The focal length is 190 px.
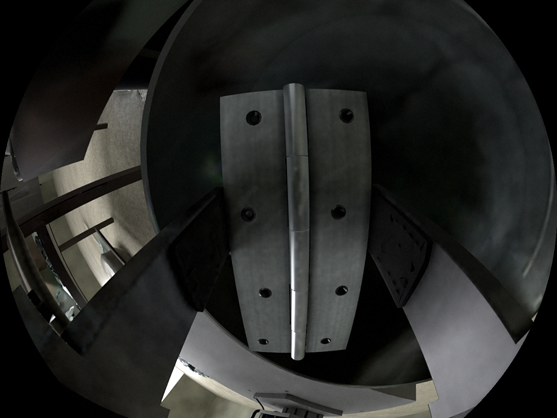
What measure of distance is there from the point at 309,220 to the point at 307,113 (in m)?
0.039

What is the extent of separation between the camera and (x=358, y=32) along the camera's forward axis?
7.6 cm

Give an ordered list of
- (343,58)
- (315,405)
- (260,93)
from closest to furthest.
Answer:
(260,93) → (343,58) → (315,405)

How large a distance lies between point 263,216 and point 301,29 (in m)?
0.117

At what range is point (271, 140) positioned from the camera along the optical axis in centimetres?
6.6

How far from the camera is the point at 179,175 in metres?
0.114

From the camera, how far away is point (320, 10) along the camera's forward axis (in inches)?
2.73

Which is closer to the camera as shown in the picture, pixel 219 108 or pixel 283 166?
pixel 283 166

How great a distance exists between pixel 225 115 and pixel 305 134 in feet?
0.101

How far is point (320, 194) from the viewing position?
69mm

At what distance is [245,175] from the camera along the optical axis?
69mm

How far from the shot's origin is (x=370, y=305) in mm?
139

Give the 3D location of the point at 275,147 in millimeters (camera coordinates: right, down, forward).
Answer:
(-1, -22, 66)

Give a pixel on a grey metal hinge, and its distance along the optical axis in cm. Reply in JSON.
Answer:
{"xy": [268, 243], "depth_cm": 7.4}

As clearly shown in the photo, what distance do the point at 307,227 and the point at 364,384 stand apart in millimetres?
157

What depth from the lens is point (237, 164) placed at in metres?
0.068

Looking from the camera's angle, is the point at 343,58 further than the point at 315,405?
No

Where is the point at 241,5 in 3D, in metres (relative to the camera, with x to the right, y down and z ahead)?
(-0.020, -0.110, 0.061)
